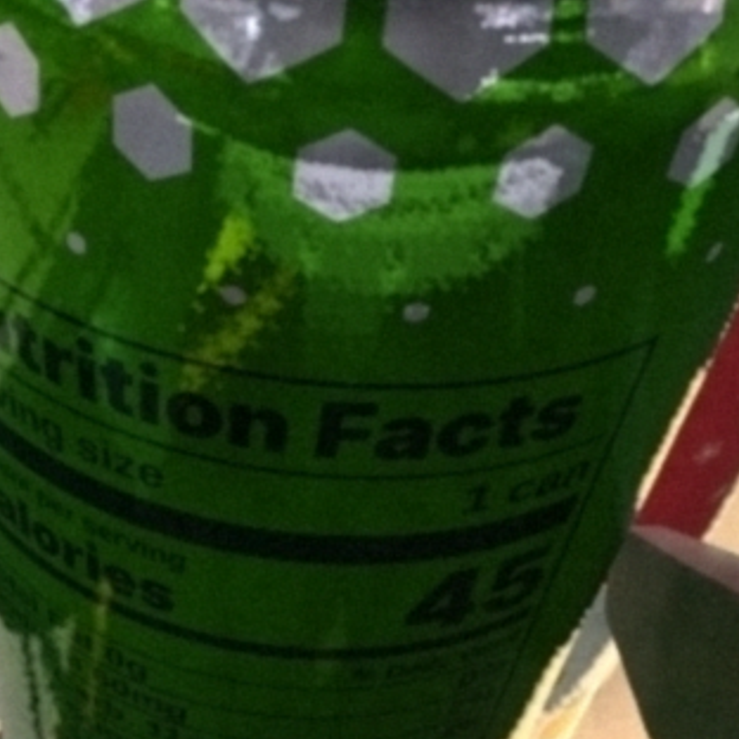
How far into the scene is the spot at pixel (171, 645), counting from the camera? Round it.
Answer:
6 cm
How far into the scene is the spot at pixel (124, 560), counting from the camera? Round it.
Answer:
6 cm
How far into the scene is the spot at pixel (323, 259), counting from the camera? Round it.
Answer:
4 cm
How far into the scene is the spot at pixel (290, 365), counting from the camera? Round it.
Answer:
5 cm
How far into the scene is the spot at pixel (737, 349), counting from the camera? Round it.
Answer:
15 cm
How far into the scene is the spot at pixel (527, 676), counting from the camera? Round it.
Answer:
8 cm
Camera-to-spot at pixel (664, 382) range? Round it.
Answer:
6 cm
